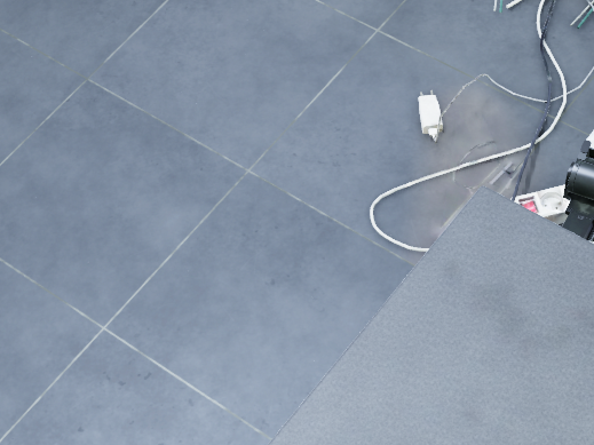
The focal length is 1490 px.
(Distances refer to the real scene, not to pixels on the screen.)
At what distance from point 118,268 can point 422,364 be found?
0.900m

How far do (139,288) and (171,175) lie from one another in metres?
0.249

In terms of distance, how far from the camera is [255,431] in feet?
7.983

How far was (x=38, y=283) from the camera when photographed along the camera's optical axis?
8.664ft

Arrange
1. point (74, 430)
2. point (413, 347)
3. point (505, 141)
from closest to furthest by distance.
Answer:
point (413, 347) < point (74, 430) < point (505, 141)

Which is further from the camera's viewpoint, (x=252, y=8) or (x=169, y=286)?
(x=252, y=8)

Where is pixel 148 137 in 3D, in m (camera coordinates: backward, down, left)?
(-2.804, -0.160, 0.281)

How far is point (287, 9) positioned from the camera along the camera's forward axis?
2.955m

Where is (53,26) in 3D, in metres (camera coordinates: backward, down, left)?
(-2.991, -0.395, 0.492)

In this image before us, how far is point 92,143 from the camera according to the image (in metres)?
2.810

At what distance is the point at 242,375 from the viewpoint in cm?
249.5

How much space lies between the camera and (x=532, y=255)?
6.435 feet

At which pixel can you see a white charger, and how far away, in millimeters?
[430,104], 2753 millimeters

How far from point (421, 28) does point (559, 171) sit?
42.7 centimetres

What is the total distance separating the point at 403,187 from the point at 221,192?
331 millimetres

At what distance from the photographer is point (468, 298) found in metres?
1.934

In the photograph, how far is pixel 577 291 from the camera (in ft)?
6.314

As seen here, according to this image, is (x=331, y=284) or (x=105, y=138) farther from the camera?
(x=105, y=138)
